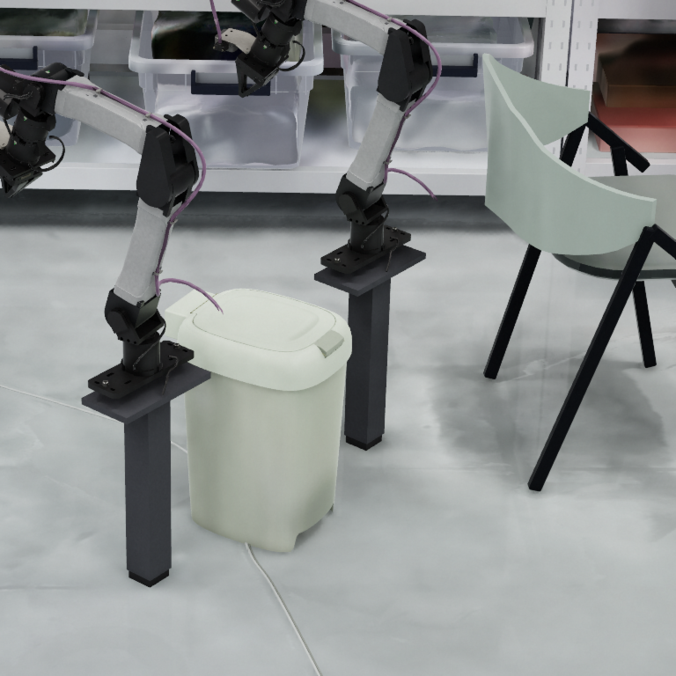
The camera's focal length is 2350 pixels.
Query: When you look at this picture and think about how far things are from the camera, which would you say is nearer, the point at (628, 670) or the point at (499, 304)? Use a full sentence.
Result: The point at (628, 670) and the point at (499, 304) differ in depth, and the closer of them is the point at (628, 670).
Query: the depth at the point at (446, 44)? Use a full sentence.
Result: The point at (446, 44) has a depth from the camera of 5.18 m.
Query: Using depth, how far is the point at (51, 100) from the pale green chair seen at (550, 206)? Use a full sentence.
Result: The point at (51, 100) and the pale green chair seen at (550, 206) sit about 0.93 m from each other.
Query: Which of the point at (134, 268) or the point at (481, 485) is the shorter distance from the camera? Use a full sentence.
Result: In this photo, of the point at (134, 268) and the point at (481, 485), the one closer to the camera is the point at (134, 268).
